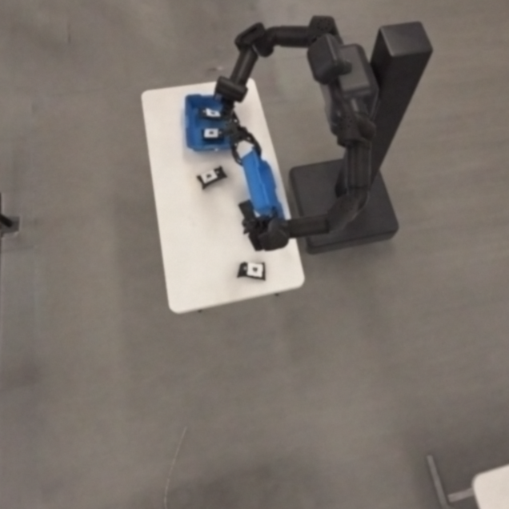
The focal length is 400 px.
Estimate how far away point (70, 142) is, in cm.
281.6
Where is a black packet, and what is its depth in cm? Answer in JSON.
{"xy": [248, 272], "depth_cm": 174.7}
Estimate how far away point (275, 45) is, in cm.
171.3
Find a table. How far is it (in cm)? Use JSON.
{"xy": [507, 505], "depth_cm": 154.6}
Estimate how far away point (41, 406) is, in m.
2.20
